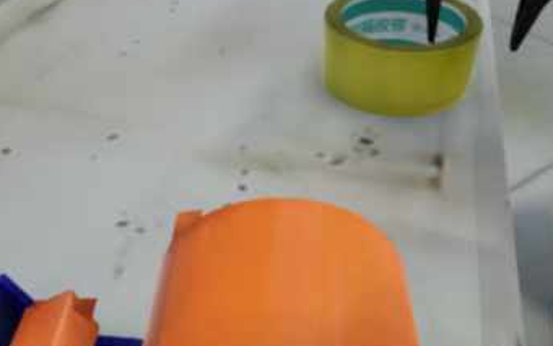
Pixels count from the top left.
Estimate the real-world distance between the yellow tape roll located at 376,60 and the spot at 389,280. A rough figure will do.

They're about 8 inches apart.

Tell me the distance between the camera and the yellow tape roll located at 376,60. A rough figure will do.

Close to 12 inches.

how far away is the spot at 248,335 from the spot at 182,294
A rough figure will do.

~1 inch

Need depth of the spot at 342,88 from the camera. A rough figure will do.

About 13 inches from the camera.

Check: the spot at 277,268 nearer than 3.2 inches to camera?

nope

